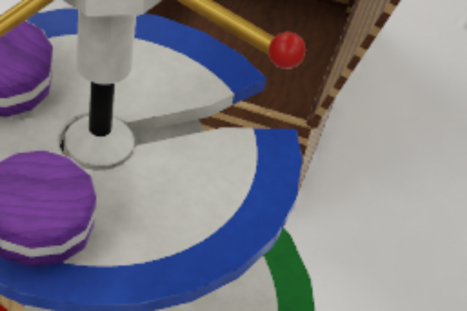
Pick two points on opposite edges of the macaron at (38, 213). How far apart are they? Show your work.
Physical size ≈ 3.7 cm
Opposite edges: (31, 151), (44, 265)
Size in the image = √((44 − 31)² + (265 − 151)²) = 115 px
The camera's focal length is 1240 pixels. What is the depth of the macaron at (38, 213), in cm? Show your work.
Distance = focal length × physical size / size in the image = 1240 × 3.7 / 115 = 39.9 cm
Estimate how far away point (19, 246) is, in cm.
38.3
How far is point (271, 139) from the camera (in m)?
0.431
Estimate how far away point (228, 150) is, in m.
0.427
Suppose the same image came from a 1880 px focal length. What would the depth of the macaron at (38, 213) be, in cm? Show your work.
Distance = focal length × physical size / size in the image = 1880 × 3.7 / 115 = 60.5 cm
